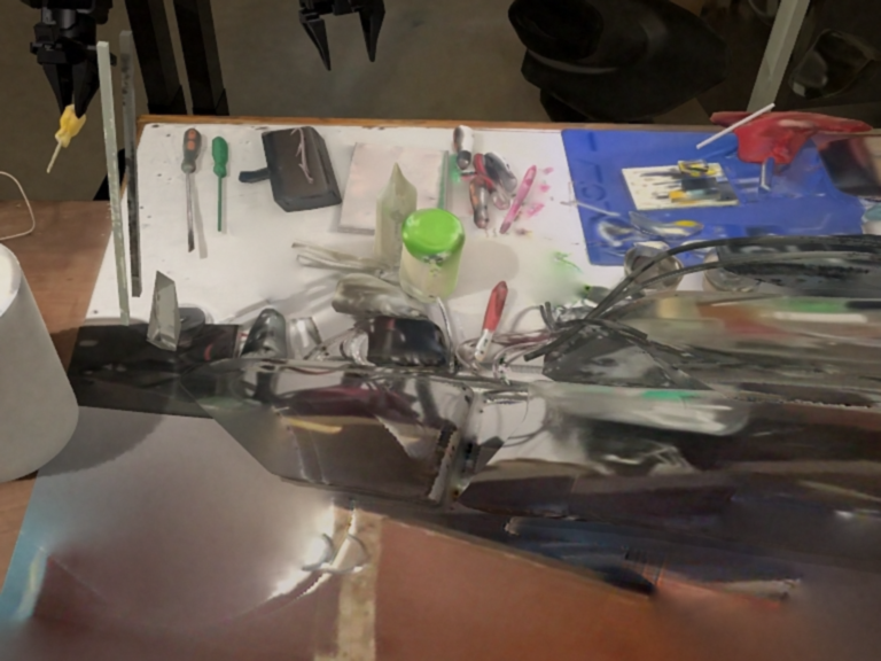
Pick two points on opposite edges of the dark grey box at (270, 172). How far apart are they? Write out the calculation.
True size ≈ 13.6 cm
Endpoints: (238, 177), (331, 165)
Size in the image = sqrt((331 - 238)^2 + (177 - 165)^2) = 94 px
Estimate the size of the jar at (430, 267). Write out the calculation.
True size ≈ 12.0 cm
Endpoints: (429, 302), (434, 209)
Size in the image = sqrt((434 - 429)^2 + (302 - 209)^2) = 93 px
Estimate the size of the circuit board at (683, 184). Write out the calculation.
True size ≈ 15.3 cm
Endpoints: (628, 188), (728, 181)
Size in the image = sqrt((728 - 628)^2 + (188 - 181)^2) = 100 px
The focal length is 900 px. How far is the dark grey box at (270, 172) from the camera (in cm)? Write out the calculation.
Distance from the camera = focal length * true size / size in the image = 900 * 13.6 / 94 = 130.2 cm
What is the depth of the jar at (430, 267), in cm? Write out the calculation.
Distance from the camera = focal length * true size / size in the image = 900 * 12.0 / 93 = 116.1 cm
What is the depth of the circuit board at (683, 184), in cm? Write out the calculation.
Distance from the camera = focal length * true size / size in the image = 900 * 15.3 / 100 = 137.7 cm
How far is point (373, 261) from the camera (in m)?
1.210
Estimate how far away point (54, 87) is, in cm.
127.4
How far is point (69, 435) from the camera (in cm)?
100.9
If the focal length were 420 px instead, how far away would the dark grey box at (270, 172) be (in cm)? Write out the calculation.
Distance from the camera = focal length * true size / size in the image = 420 * 13.6 / 94 = 60.8 cm
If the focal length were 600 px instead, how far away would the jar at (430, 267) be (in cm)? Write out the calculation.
Distance from the camera = focal length * true size / size in the image = 600 * 12.0 / 93 = 77.4 cm
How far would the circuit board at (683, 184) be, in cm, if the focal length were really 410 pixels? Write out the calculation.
Distance from the camera = focal length * true size / size in the image = 410 * 15.3 / 100 = 62.7 cm
